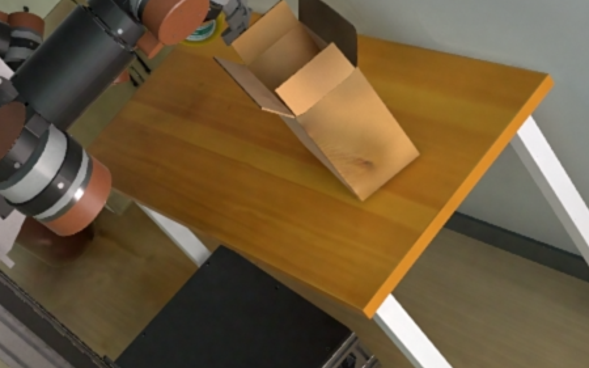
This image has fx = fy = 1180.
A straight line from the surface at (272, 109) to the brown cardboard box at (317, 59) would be 0.10 m long.
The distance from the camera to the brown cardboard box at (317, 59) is 1.84 m.
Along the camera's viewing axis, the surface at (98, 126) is 3.62 m out.
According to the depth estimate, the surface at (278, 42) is 2.05 m from the camera.
